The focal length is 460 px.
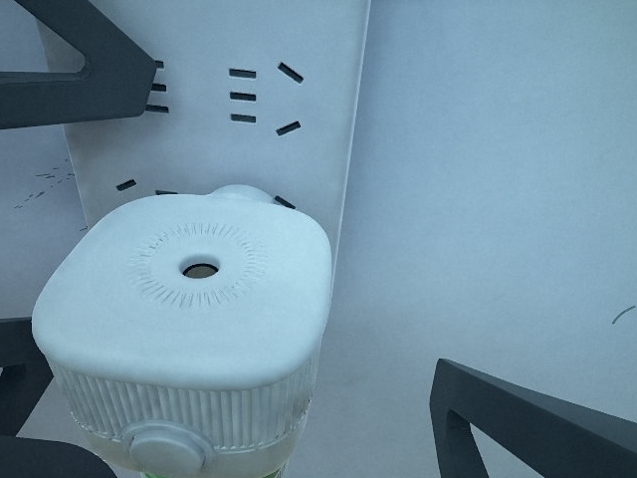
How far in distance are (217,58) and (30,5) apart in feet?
0.143

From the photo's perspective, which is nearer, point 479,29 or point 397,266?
point 479,29

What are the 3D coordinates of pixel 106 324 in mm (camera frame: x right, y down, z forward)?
(-39, 16, 84)

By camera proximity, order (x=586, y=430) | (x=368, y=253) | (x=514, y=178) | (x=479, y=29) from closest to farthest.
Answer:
1. (x=586, y=430)
2. (x=479, y=29)
3. (x=514, y=178)
4. (x=368, y=253)

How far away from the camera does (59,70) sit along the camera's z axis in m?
0.129

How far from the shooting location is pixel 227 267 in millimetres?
102

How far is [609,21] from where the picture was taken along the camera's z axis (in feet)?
0.492

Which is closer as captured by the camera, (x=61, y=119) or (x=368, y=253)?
(x=61, y=119)

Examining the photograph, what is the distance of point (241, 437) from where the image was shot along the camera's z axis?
9.3 centimetres

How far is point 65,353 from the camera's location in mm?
81

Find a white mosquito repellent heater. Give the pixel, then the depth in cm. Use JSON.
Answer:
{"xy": [142, 329], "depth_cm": 8.4}

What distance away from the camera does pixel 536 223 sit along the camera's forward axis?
0.191 m

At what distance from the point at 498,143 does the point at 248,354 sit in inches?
5.27

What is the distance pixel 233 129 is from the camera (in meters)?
0.135

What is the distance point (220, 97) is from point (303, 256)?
56 millimetres

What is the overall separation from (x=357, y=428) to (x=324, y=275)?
7.63 inches

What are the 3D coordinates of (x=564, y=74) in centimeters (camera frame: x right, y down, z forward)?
(8.6, -5.7, 15.9)

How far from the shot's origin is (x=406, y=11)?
15.0cm
